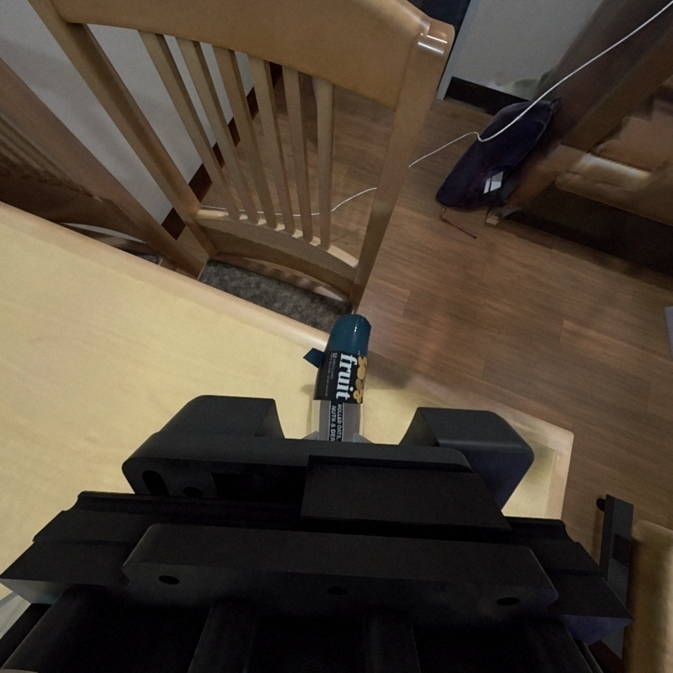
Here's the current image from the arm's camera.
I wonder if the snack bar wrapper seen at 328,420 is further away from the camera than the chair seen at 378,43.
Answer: No
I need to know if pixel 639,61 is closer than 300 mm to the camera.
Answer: No
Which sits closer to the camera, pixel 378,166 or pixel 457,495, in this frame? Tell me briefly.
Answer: Pixel 457,495, by the look of it.
